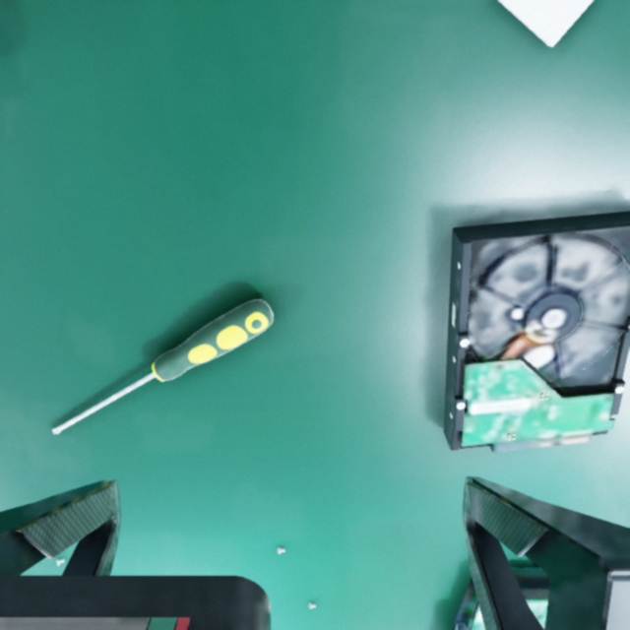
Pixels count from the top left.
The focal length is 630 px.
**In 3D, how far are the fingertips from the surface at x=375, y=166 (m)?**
around 0.198 m

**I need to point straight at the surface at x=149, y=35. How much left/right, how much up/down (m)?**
left by 0.069 m, up by 0.145 m

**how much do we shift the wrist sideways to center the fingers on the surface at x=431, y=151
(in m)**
right by 0.065 m

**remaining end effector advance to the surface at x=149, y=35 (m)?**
around 0.150 m

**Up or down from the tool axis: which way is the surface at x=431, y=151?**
up

